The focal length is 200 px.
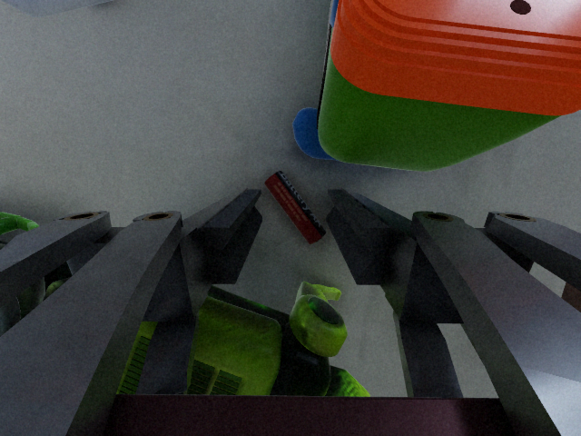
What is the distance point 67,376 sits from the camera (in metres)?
0.014

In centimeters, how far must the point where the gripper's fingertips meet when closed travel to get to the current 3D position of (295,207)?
0.3

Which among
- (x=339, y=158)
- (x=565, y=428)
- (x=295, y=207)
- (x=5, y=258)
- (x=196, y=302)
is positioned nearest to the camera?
(x=565, y=428)

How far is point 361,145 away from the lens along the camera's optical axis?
0.226 feet

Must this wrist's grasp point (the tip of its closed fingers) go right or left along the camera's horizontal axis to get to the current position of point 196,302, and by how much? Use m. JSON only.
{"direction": "left", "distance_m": 0.027}

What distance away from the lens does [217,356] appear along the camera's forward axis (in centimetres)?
6.5

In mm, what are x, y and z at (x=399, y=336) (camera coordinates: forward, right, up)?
(48, 27, -29)

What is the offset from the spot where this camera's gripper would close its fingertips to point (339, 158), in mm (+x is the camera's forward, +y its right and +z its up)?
(-36, 18, 17)

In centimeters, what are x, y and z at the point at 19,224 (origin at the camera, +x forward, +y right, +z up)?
(11.6, -15.7, -0.4)

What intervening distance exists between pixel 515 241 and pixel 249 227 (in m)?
0.084

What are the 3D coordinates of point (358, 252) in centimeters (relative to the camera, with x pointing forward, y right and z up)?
(6.9, 2.3, -1.2)

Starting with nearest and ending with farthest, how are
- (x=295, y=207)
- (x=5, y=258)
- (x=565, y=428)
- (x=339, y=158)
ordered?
1. (x=565, y=428)
2. (x=5, y=258)
3. (x=339, y=158)
4. (x=295, y=207)

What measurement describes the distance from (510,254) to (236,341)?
7.9 centimetres

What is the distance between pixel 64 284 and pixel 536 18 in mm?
82

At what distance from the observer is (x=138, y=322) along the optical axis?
0.87 inches

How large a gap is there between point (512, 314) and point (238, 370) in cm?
7.3

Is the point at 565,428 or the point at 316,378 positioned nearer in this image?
the point at 565,428

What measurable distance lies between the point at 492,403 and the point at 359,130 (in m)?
0.061

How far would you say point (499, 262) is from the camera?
28 mm

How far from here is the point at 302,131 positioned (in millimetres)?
102

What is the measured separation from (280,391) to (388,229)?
2.55 inches

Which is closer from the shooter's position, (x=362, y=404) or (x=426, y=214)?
(x=362, y=404)

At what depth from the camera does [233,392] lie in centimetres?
6.6

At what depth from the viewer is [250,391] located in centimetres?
6.6

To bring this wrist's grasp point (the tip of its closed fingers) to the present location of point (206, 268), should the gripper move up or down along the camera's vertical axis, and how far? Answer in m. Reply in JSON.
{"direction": "down", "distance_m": 0.023}

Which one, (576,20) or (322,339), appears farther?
(322,339)

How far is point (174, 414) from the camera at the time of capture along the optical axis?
0.015m
